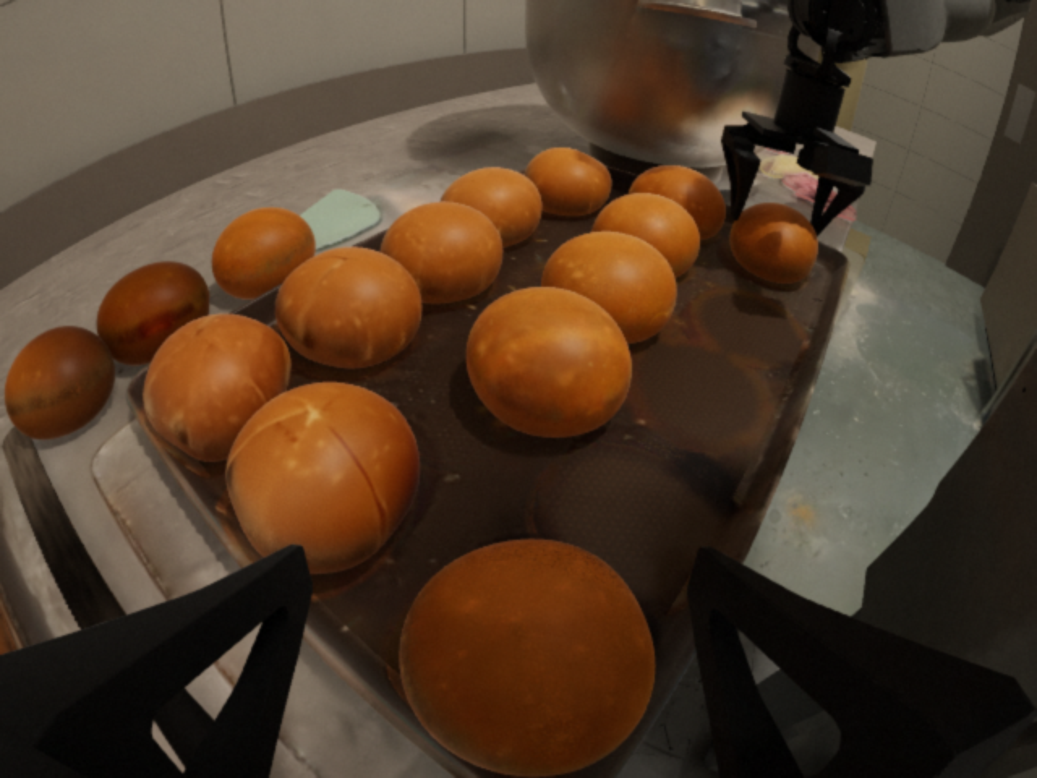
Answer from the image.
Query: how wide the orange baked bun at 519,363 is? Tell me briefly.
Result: 9.3cm
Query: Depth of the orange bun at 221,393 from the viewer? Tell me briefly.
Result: Depth: 25.1cm.
